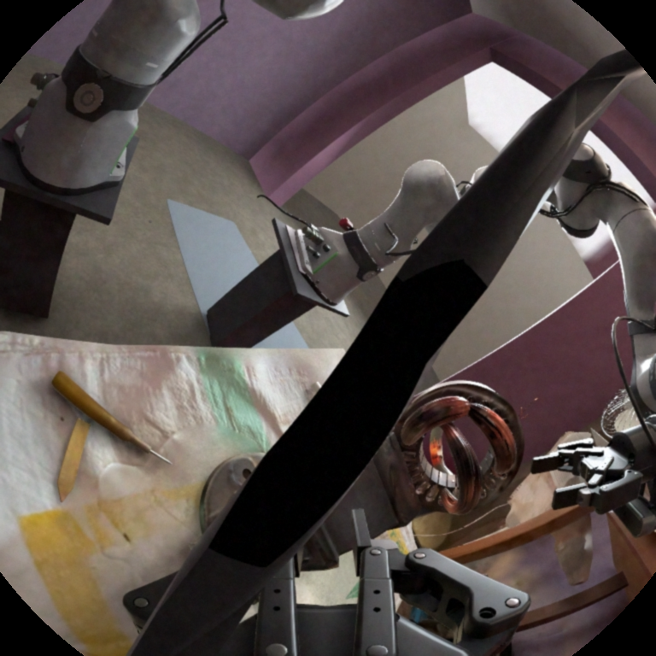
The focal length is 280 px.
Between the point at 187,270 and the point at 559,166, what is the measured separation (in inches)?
39.85

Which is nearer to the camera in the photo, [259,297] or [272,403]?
[272,403]

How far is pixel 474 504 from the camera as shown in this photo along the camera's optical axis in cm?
20.0

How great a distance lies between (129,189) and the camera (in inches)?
31.11

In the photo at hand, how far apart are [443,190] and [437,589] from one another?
57.4 centimetres

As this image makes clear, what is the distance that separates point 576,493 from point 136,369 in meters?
0.459

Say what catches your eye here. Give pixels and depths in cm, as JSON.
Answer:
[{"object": "yellow handled screwdriver", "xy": [110, 422], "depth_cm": 17.8}, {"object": "motor stator", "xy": [435, 493], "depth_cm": 25.7}, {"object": "fan", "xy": [623, 424], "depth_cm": 57.2}]

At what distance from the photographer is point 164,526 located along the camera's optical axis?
0.579 ft

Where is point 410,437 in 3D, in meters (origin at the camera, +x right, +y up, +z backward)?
(0.082, -0.109, -0.257)

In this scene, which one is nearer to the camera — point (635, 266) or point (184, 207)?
point (635, 266)

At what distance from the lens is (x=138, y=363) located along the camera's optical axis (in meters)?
0.240

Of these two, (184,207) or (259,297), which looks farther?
(184,207)

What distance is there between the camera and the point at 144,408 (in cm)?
22.4

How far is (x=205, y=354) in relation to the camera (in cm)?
32.2

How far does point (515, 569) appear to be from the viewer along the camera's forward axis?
0.676 m

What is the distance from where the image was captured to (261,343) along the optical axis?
1009mm

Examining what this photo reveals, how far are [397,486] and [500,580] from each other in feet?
3.848

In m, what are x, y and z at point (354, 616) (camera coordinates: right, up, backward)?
(0.008, -0.092, -0.056)
